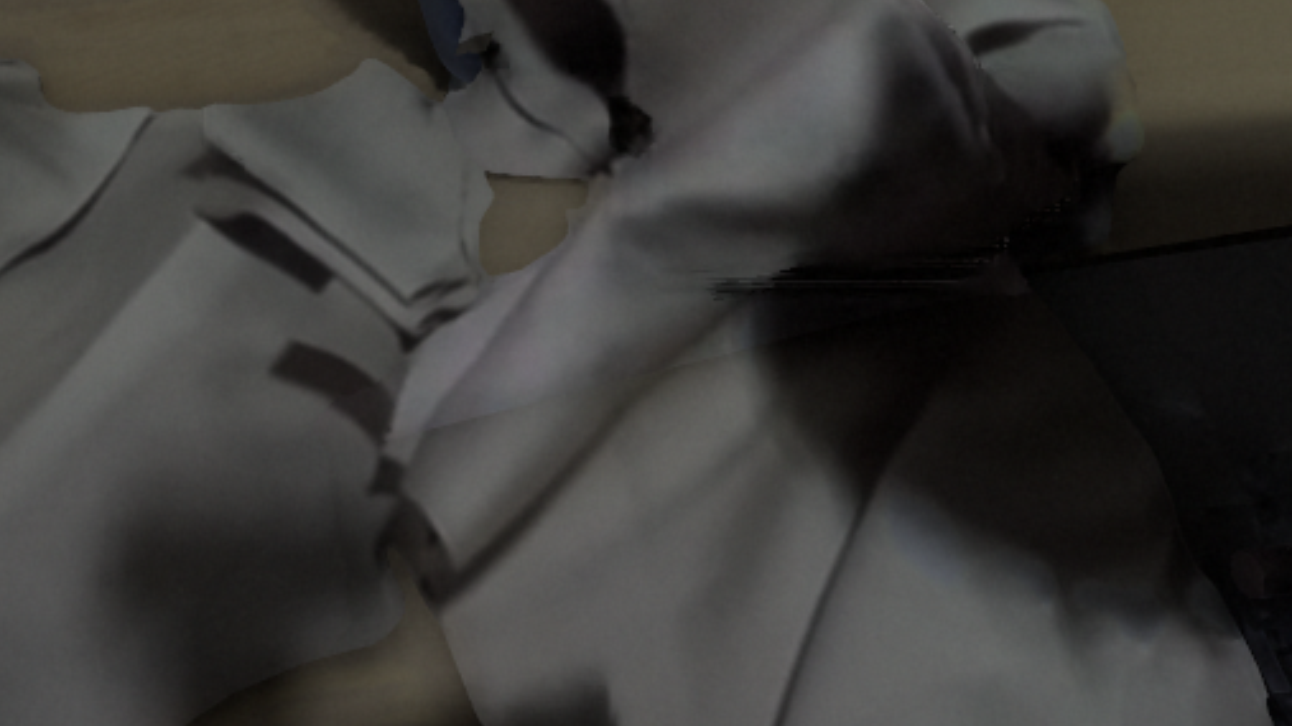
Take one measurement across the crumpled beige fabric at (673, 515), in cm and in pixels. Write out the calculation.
Actual size ≈ 16.8 cm
Edges: (349, 613), (1105, 385)
Size in pixels = √((1105 - 349)² + (613 - 385)²) = 790 px
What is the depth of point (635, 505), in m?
0.178
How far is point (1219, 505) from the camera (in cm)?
18.7
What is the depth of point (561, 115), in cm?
22.0
